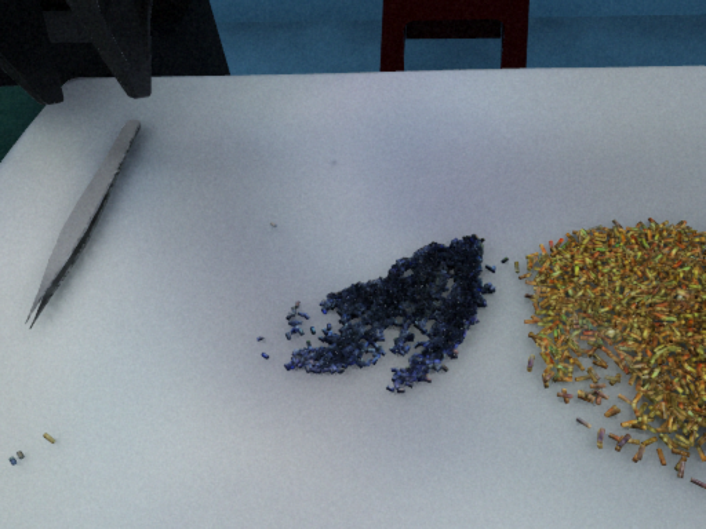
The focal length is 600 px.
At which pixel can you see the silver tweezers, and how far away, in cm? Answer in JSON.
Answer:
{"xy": [77, 229], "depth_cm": 22.7}

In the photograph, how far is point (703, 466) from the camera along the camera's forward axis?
16.1 cm

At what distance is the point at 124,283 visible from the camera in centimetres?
21.8

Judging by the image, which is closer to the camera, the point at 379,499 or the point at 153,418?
the point at 379,499

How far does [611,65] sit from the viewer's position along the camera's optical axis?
152.9 cm

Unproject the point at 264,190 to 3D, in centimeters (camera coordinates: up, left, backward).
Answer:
(3.0, 3.6, -24.2)

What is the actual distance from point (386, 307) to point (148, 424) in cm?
8.3

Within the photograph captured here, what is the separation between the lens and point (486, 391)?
0.18 m

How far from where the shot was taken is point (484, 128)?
0.831 ft

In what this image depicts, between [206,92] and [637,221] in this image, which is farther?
[206,92]

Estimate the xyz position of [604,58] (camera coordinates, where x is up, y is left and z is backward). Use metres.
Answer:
(0.534, -0.652, -1.549)

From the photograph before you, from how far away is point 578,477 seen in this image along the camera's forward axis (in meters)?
0.16

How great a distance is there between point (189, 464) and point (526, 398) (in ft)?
0.33

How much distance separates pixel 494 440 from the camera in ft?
0.56

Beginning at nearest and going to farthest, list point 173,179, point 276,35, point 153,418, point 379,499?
point 379,499 → point 153,418 → point 173,179 → point 276,35

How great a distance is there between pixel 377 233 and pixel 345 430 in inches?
3.03

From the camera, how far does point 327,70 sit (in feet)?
5.33
